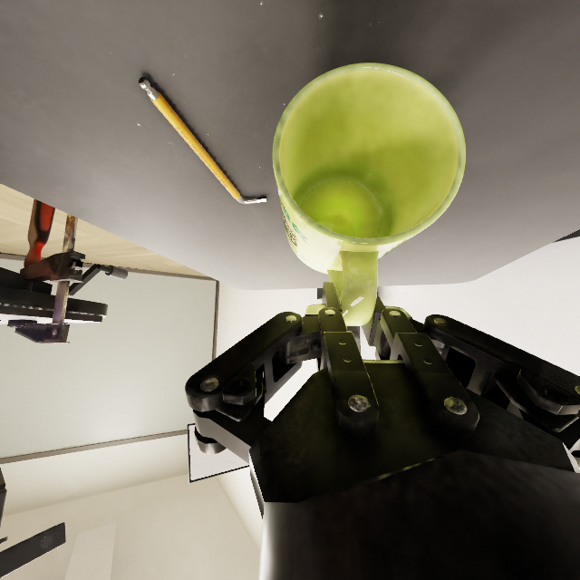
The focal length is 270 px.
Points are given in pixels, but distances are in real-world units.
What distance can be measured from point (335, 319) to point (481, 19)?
0.172m

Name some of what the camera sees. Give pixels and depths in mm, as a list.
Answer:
- yellow green cup [386, 186]: 197 mm
- allen key [195, 145]: 220 mm

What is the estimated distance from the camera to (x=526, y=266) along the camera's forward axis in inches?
33.49

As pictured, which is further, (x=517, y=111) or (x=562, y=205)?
(x=562, y=205)

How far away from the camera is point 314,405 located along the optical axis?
8.1 centimetres

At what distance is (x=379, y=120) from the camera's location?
0.499 ft

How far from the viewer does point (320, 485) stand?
60 mm

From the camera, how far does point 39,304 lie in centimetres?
37.3

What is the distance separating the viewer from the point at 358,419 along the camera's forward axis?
0.069 m

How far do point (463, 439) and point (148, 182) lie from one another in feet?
1.082

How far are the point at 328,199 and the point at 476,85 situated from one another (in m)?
0.115

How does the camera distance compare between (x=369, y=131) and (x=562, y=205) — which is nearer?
(x=369, y=131)

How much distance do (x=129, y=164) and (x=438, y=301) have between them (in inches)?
44.72

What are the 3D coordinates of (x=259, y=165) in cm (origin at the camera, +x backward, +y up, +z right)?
(-25.6, 11.9, -2.9)

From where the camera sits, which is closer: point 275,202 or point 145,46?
point 145,46

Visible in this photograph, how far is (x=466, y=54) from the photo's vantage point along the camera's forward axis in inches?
6.12

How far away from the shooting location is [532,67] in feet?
0.532

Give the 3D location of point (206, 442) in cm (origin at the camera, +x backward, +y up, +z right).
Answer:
(-9.0, -5.1, -2.8)
